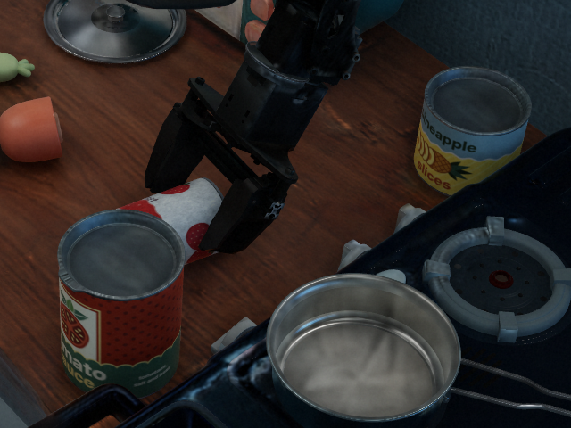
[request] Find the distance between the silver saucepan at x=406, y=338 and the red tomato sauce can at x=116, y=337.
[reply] Roughly 15.2 cm
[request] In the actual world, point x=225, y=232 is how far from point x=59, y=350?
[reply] Roughly 11.3 cm
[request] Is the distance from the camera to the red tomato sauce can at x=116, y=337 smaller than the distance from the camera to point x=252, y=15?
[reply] Yep
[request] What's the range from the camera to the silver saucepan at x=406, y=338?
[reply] Roughly 82.8 cm
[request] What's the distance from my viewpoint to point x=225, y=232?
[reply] Roughly 87.8 cm
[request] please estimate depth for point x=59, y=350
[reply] Roughly 87.3 cm
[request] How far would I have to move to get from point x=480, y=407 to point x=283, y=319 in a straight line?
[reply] Roughly 11.3 cm
